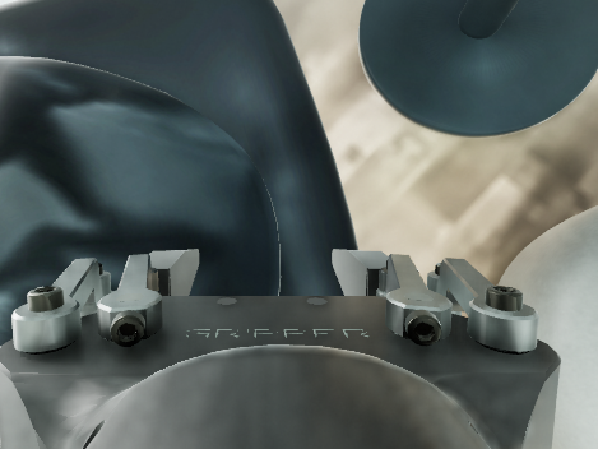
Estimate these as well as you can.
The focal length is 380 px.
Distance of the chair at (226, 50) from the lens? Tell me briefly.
About 300 mm from the camera.
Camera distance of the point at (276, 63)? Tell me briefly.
Maybe 297 mm.
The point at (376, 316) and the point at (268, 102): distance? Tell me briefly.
That's roughly 244 mm.
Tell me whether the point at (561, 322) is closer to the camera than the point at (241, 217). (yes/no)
no
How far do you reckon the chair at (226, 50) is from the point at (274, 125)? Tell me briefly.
About 78 mm.
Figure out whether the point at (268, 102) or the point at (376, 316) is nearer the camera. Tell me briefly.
The point at (376, 316) sits closer.
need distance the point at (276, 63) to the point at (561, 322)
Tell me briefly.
Just about 438 mm.
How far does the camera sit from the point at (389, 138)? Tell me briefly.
765 mm or so.
